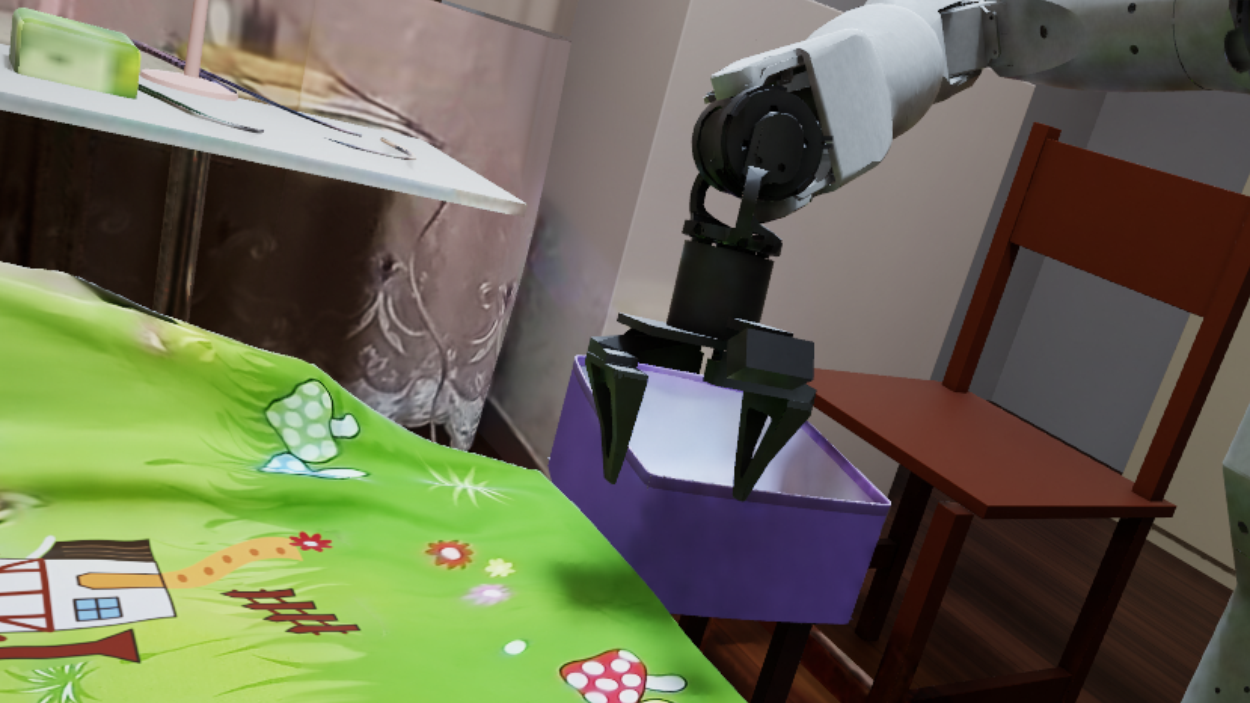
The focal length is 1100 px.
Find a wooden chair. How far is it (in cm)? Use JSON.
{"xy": [1020, 469], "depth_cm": 160.0}
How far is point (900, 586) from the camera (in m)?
2.42
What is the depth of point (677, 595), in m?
0.95
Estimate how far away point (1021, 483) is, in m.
1.54
